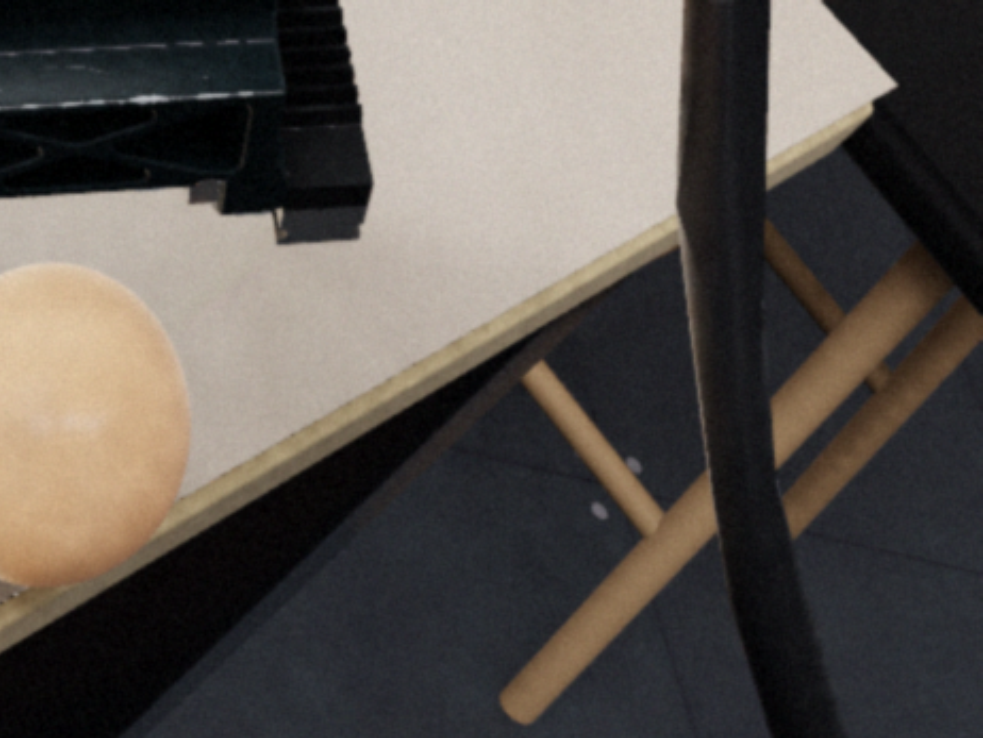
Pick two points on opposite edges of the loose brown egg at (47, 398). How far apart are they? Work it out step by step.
Real size ~ 4.5 cm
Opposite edges: (47, 263), (47, 586)
Apparent size = 586 - 263 = 323 px
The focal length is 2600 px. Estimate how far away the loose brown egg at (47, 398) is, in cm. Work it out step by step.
Depth = focal length * real size / apparent size = 2600 * 4.5 / 323 = 36.2 cm
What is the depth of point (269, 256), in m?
0.445
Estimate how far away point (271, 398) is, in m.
0.424
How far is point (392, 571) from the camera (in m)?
1.701
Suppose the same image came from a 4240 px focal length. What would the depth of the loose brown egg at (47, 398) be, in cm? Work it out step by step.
Depth = focal length * real size / apparent size = 4240 * 4.5 / 323 = 59.1 cm
